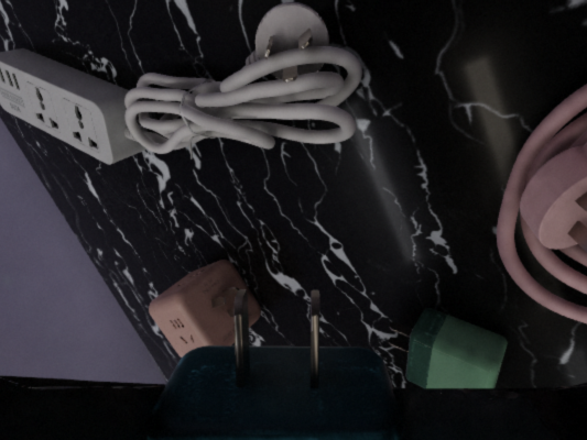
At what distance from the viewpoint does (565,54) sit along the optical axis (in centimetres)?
14.9

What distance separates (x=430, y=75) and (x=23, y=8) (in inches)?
13.30

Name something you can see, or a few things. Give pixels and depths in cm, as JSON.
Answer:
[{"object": "white power strip", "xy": [97, 113], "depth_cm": 29.5}, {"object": "coiled white cable", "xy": [290, 50], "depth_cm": 17.8}, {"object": "green block", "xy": [479, 363], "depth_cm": 20.5}]

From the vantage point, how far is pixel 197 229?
1.141 ft

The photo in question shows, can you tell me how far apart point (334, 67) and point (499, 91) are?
0.255 ft

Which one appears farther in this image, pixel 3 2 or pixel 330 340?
pixel 3 2

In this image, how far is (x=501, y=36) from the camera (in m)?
0.16

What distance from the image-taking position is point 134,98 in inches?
10.51

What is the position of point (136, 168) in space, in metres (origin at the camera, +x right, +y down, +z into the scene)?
(-0.132, -0.043, 0.360)

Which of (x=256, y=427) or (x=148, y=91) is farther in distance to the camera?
(x=148, y=91)

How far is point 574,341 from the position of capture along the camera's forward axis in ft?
0.65

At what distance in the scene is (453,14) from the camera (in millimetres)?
164

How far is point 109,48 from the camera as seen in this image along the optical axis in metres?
0.30

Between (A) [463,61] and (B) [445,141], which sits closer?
(A) [463,61]

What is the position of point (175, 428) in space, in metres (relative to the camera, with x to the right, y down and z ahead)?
(-0.018, 0.031, 0.064)

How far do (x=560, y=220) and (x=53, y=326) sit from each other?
0.59 meters

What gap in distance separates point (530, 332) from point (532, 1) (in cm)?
15.4

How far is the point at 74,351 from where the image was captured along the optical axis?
56.8cm
